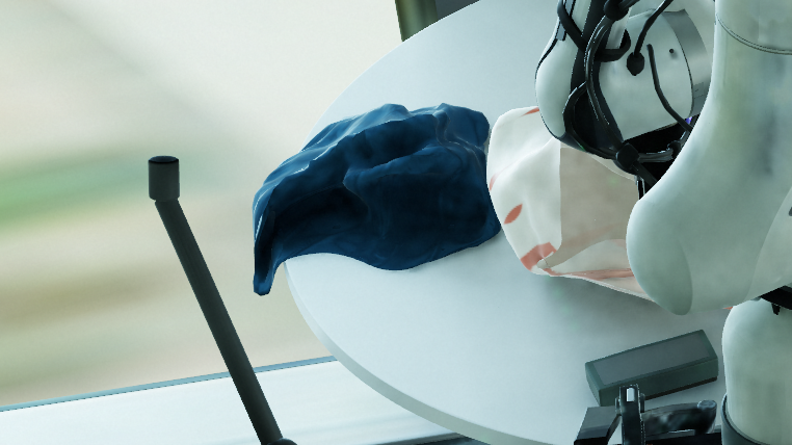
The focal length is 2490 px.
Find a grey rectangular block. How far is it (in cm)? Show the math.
Location: (664, 371)
Endpoints: (590, 388), (715, 352)
Apparent span = √((715 − 590)² + (388 − 352)²) = 130 px
Actual span ≈ 12.8 cm
Distance from the camera = focal length × actual span / apparent span = 2490 × 12.8 / 130 = 245.2 cm
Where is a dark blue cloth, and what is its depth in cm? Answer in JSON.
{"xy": [400, 160], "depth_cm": 264.1}
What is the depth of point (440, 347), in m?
2.536
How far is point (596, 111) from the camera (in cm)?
198.7
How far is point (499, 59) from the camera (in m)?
2.971
